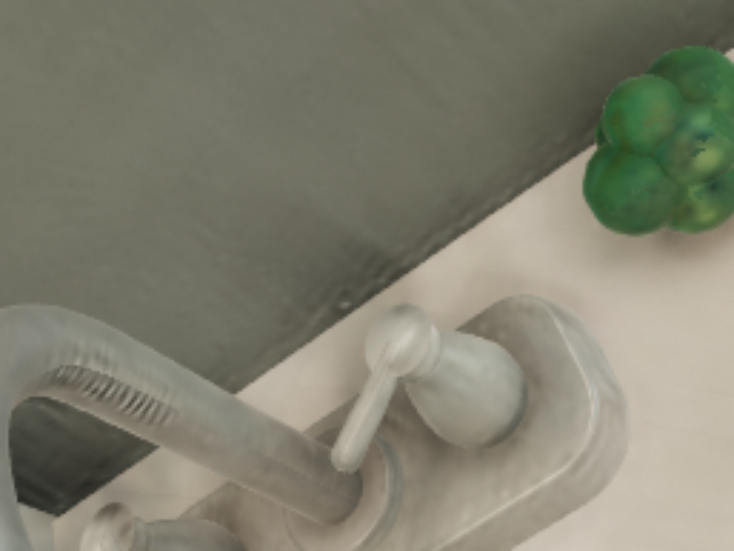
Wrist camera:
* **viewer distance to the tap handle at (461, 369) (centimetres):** 29.2
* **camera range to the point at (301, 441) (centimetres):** 30.4
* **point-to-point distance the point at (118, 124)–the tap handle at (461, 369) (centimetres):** 10.7
